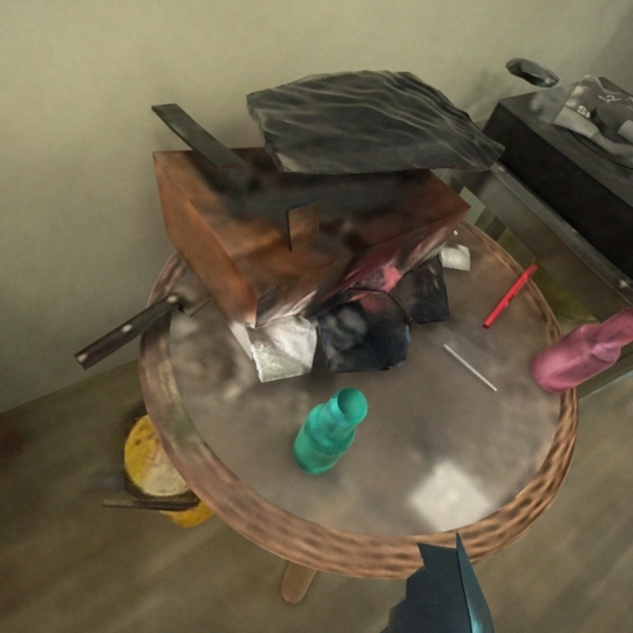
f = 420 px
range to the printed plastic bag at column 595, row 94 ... 68.9 cm.
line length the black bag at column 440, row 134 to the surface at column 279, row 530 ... 36.9 cm.
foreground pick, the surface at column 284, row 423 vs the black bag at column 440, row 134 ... The black bag at column 440, row 134.
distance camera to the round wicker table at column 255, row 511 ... 36.7 cm.
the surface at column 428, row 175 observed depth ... 47.7 cm.
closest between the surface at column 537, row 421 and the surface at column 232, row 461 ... The surface at column 232, row 461.
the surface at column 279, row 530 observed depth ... 36.4 cm.
